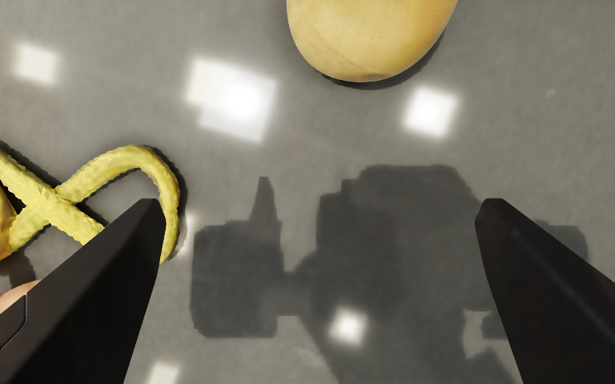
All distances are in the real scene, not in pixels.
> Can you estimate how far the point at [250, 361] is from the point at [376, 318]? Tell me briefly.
It comes to 0.077 meters.
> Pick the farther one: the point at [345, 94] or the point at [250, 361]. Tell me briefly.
The point at [250, 361] is more distant.
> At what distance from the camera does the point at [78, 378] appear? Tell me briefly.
Approximately 0.068 meters.
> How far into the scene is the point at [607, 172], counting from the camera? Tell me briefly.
0.188 meters, roughly.
